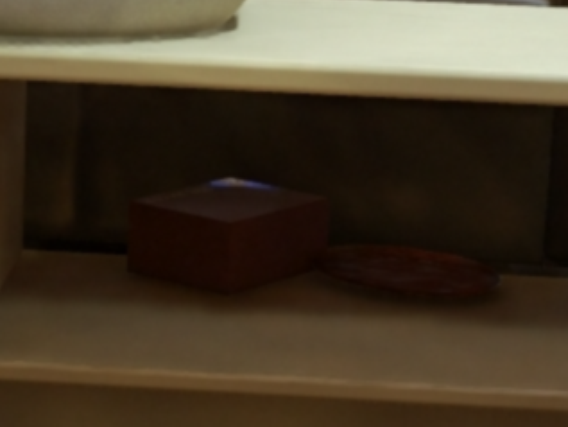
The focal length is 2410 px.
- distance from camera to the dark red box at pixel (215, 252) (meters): 2.69
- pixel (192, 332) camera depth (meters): 2.54
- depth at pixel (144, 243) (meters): 2.76
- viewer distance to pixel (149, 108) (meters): 3.00
